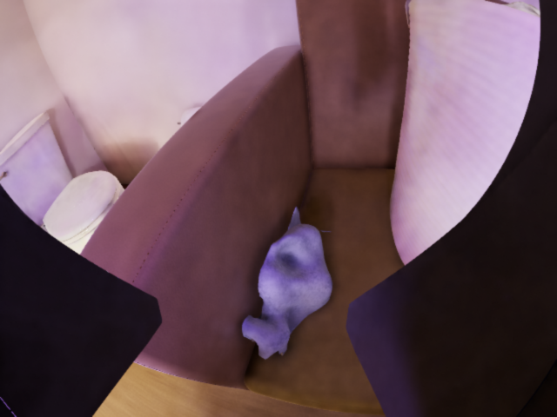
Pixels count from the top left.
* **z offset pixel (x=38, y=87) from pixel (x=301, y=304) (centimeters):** 43.5
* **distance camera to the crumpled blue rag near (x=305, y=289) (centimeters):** 31.6
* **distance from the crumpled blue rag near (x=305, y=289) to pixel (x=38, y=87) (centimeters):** 157.5
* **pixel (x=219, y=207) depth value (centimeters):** 22.2
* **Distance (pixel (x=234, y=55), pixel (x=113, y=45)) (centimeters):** 54.3
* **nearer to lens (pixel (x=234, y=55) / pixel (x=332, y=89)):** pixel (x=332, y=89)
